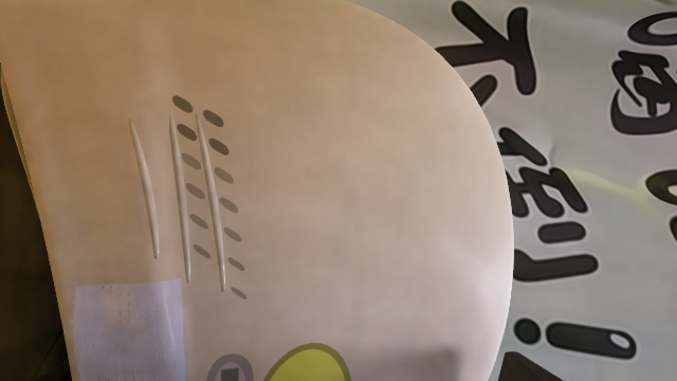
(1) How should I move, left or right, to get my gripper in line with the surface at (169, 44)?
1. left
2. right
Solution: 1
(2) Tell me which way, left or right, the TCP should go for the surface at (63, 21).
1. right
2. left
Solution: 2
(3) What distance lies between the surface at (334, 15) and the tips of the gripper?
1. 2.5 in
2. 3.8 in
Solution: 2
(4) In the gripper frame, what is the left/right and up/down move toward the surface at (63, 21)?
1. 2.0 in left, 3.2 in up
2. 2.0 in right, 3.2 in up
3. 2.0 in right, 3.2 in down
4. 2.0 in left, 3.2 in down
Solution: 1
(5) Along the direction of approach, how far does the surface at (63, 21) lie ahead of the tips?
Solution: 0.7 in
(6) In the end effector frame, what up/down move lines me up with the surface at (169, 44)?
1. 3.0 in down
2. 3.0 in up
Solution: 2
